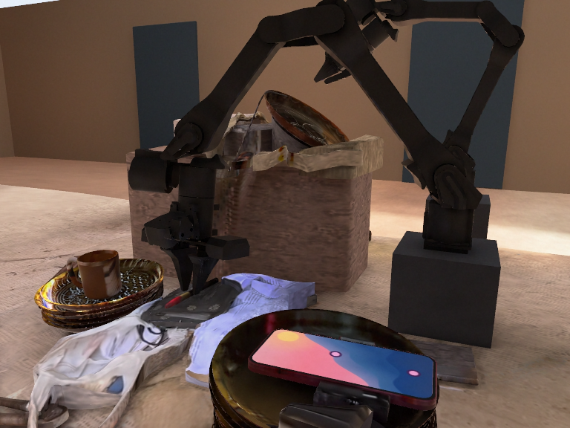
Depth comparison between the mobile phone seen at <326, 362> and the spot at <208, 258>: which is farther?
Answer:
the spot at <208, 258>
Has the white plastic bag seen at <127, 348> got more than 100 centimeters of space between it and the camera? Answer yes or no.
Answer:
no
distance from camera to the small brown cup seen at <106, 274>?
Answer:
about 69.4 centimeters
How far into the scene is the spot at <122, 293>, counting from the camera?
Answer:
about 71.8 centimeters
